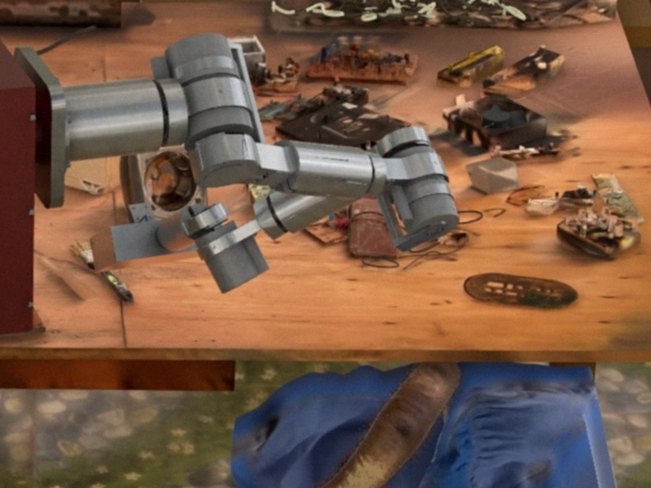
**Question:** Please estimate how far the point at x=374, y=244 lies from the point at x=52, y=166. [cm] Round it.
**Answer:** 92 cm.

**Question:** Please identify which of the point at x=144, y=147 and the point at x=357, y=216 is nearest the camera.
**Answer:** The point at x=144, y=147.

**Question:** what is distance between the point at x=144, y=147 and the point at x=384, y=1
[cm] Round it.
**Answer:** 149 cm.

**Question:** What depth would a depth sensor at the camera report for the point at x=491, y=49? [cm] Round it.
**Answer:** 496 cm.

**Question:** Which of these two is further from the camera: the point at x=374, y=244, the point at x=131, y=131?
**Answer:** The point at x=374, y=244.

